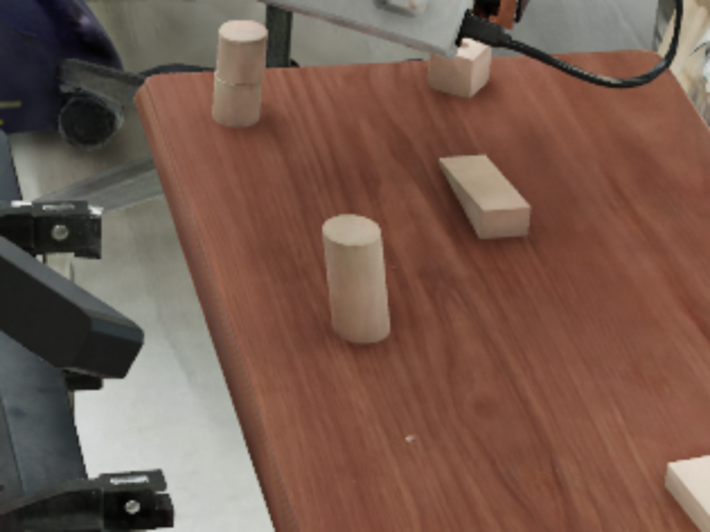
Work out whether the long wooden block located at (508,213) or the surface at (111,48) is the more distant one.
The surface at (111,48)
Is the tall wooden cylinder located at (359,269) less than 1 m from the camera? Yes or no?
No
I'd like the distance from the camera to the short wooden cylinder located at (231,100).
1.71 m
depth of the surface at (102,364)
1.07 m
How much distance separates the camera from the surface at (138,190)?
2.87 m
Depth check: which is nearer the camera, the surface at (686,39) or the surface at (89,19)?
The surface at (686,39)
Estimate depth: the surface at (89,93).
3.16 m
Determine whether the surface at (339,278) is located at a distance greater than 2.1 m from the camera. Yes or no?
No
